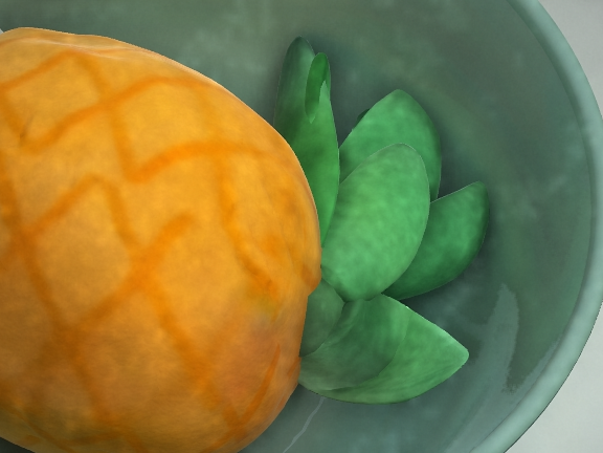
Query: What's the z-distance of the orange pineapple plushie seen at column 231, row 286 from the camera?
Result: 481 mm
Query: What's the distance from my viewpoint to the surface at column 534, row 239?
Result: 513 mm
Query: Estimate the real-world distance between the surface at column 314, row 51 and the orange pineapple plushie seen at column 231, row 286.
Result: 93 mm
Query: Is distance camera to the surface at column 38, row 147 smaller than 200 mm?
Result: No
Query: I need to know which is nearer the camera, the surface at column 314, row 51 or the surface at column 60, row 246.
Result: The surface at column 60, row 246
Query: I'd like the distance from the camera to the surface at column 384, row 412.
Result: 544 mm
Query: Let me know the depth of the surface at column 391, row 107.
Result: 547 mm
